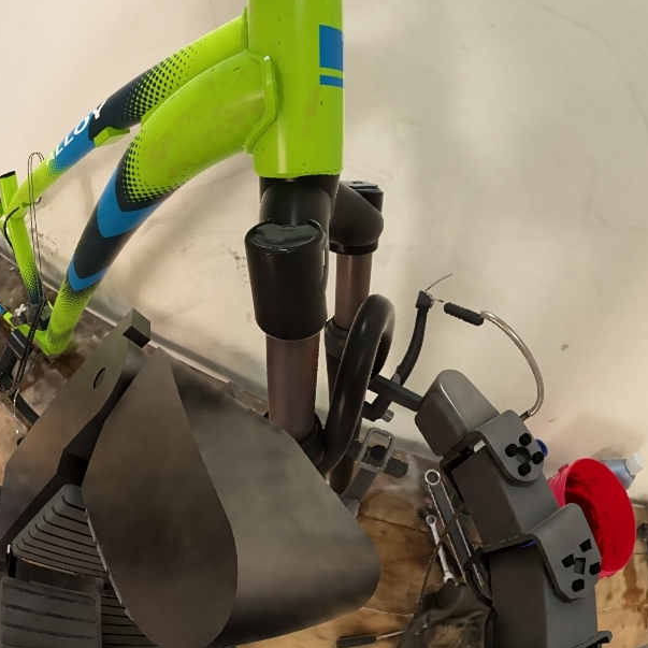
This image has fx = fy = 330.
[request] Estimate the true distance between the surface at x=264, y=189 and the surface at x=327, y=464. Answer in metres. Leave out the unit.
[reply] 0.170
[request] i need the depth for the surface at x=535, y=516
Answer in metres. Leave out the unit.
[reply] 0.072
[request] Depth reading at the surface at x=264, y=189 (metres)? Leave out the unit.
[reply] 0.163
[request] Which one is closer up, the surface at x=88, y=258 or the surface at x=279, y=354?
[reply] surface at x=279, y=354
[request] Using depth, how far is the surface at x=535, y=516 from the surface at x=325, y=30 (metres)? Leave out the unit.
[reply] 0.205
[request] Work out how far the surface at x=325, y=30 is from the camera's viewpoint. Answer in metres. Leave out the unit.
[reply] 0.111
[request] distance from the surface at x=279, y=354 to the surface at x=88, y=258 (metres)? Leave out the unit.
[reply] 0.230
